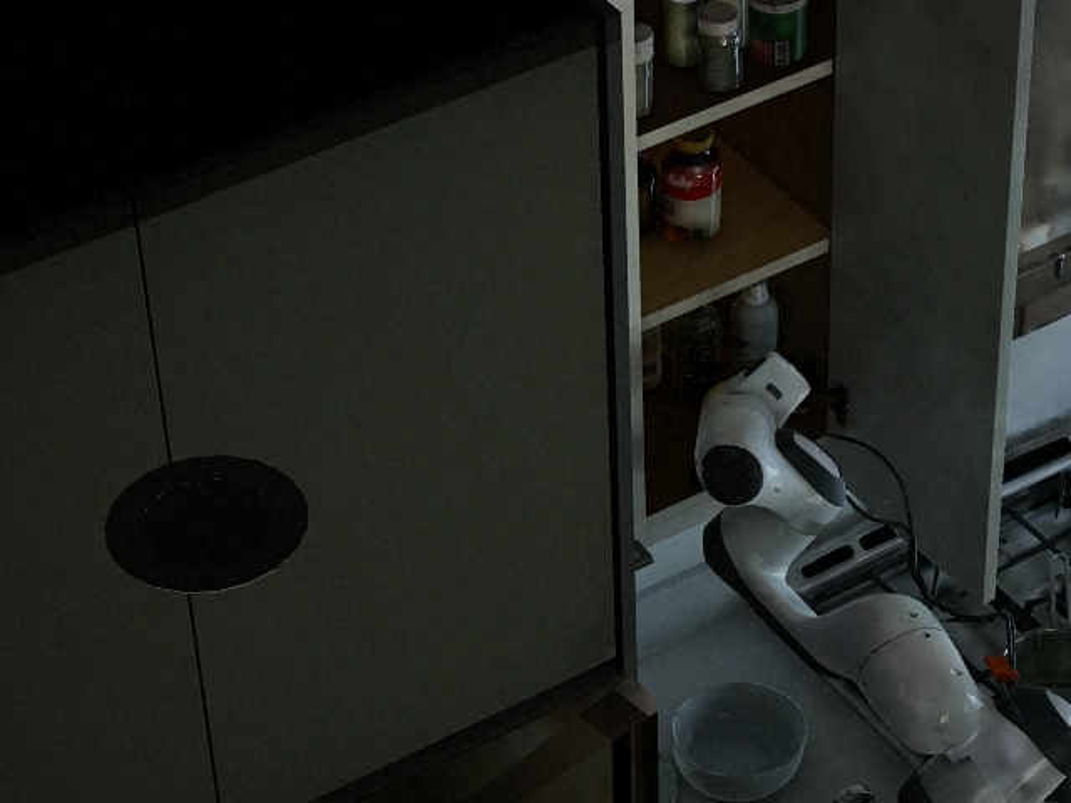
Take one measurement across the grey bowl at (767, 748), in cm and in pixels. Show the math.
Physical span ~ 17.7 cm
Edge pixels: (672, 741), (806, 741)
Span in pixels = 806 - 672 = 134 px
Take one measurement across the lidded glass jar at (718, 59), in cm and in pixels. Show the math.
Physical span ~ 4.8 cm
Edge pixels: (698, 60), (741, 58)
Span in pixels = sqrt((741 - 698)**2 + (60 - 58)**2) = 43 px
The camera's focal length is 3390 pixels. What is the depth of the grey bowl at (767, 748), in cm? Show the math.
Depth = focal length * physical span / span in pixels = 3390 * 17.7 / 134 = 447.8 cm
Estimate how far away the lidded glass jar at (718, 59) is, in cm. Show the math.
Depth = focal length * physical span / span in pixels = 3390 * 4.8 / 43 = 378.4 cm
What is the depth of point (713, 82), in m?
3.766
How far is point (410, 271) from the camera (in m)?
2.966
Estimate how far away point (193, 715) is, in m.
3.121
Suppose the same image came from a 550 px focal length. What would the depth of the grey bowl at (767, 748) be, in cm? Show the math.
Depth = focal length * physical span / span in pixels = 550 * 17.7 / 134 = 72.6 cm
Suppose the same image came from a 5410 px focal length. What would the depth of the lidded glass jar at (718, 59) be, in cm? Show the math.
Depth = focal length * physical span / span in pixels = 5410 * 4.8 / 43 = 603.9 cm
